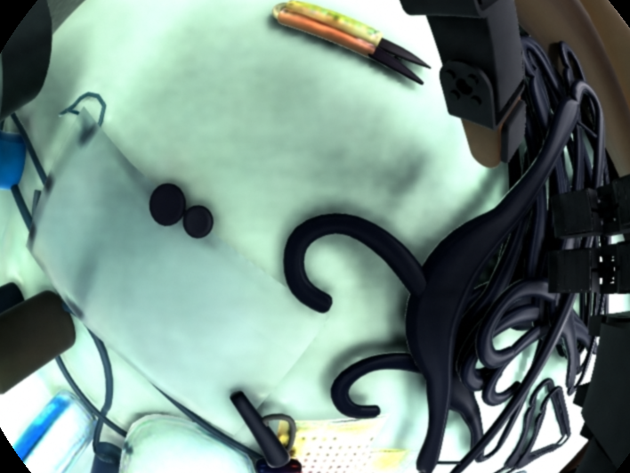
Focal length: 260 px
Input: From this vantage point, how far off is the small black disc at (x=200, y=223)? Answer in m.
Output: 0.124
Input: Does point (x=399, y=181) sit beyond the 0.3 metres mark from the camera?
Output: No
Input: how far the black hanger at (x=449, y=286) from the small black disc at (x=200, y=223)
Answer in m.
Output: 0.133
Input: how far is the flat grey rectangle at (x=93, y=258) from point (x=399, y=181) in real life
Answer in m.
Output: 0.185
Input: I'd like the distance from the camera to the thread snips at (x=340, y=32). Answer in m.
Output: 0.110
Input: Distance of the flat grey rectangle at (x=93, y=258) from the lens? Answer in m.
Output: 0.114
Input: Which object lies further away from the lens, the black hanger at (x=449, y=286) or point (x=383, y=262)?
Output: point (x=383, y=262)
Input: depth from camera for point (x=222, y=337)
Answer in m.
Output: 0.133
